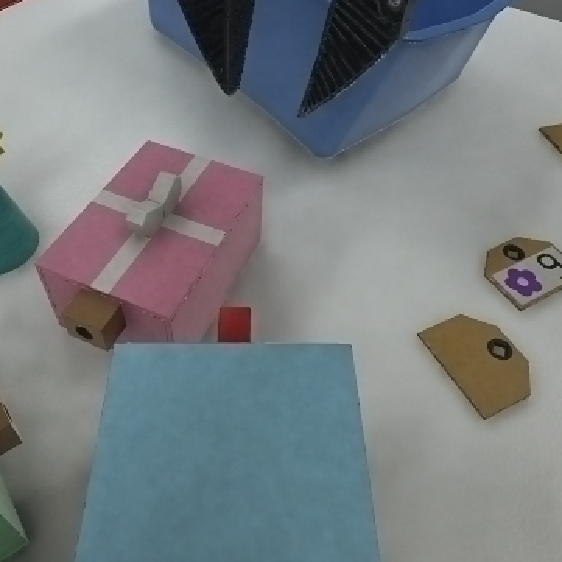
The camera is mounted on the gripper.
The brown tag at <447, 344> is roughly 5.3 centimetres across.
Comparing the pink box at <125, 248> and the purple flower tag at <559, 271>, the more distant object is the purple flower tag.
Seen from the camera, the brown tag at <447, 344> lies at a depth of 30.5 centimetres.
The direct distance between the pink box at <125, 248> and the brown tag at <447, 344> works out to 17.5 centimetres.
